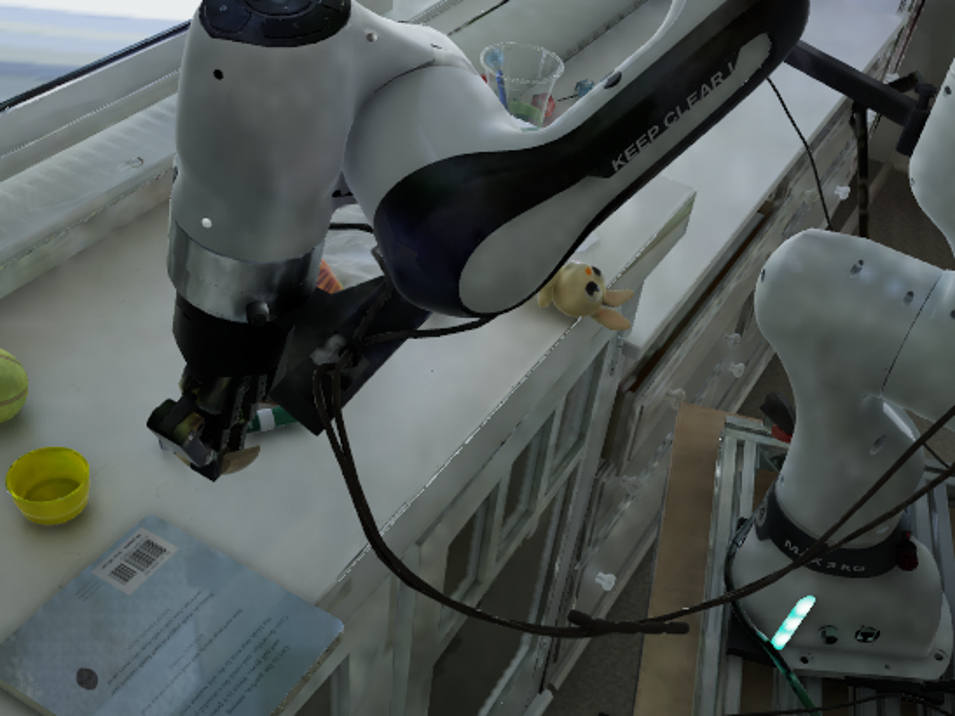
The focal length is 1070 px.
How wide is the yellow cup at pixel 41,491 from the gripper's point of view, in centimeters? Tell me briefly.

Looks like 5.8cm.

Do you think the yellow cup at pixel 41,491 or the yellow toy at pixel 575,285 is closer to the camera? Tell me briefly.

Going with the yellow cup.

